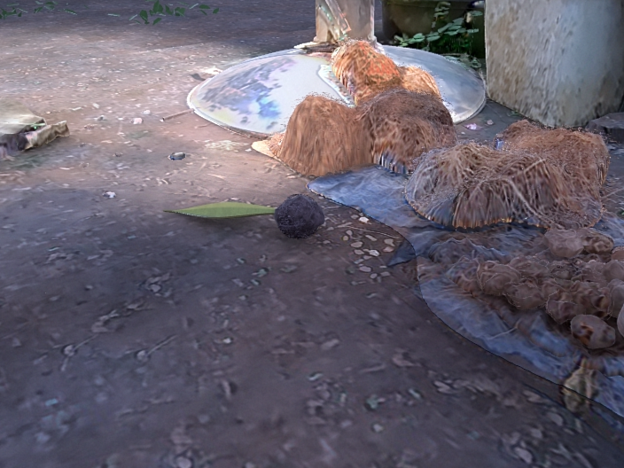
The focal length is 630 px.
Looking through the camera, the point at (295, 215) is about 66.4 centimetres away.
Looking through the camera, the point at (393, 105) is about 82.9 centimetres away.
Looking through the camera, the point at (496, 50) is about 108.7 centimetres away.
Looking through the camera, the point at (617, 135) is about 92.5 centimetres away.
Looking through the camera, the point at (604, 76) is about 95.8 centimetres away.
